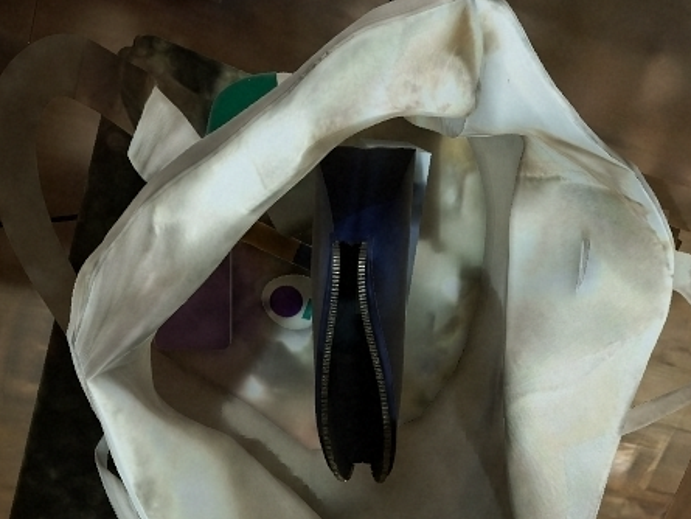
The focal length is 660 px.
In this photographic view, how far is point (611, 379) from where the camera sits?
29.8cm

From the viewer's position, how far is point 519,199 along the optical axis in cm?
30.2

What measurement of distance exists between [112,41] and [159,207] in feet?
2.302

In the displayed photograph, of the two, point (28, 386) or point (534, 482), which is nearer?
point (534, 482)

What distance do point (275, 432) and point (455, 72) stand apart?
1.059 ft

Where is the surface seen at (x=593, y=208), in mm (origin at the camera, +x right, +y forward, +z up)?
(110, 289, 22)

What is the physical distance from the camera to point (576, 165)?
0.271 metres

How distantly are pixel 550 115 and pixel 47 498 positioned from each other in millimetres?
449

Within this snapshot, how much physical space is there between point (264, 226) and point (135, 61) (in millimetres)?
128

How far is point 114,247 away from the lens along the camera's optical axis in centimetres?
24.9

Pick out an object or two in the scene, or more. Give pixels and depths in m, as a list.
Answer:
- dark blue pouch (345, 219): 0.314 m

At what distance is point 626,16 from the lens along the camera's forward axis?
0.886 meters

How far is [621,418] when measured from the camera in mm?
295

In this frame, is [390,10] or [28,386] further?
[28,386]

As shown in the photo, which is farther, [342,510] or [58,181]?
[58,181]

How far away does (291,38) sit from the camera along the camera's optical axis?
34.01 inches

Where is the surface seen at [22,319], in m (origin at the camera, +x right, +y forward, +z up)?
(-0.440, 0.931, -0.082)

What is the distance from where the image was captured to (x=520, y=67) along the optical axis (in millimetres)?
241
